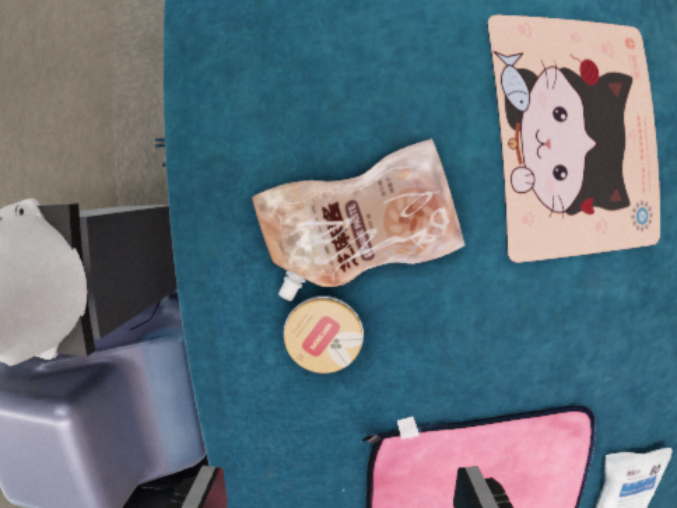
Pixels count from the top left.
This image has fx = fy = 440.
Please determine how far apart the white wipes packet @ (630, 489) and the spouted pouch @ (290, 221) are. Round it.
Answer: 22 inches
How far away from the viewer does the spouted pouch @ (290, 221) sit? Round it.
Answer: 16 inches
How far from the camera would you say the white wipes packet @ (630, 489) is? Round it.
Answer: 18 inches
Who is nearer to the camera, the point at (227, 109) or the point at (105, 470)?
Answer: The point at (227, 109)
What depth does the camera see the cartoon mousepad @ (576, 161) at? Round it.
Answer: 16 inches
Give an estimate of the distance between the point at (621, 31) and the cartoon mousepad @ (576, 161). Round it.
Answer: 7 inches
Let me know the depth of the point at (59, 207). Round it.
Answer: 16 inches
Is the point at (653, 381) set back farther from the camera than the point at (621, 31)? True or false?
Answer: True
